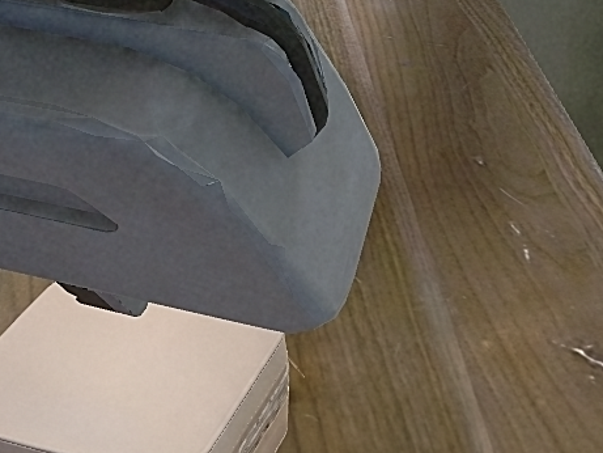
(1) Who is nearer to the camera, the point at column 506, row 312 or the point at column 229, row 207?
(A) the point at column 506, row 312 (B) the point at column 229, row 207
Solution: (B)
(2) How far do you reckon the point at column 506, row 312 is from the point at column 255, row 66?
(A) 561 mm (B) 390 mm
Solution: (B)
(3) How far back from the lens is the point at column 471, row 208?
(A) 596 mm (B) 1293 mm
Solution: (A)
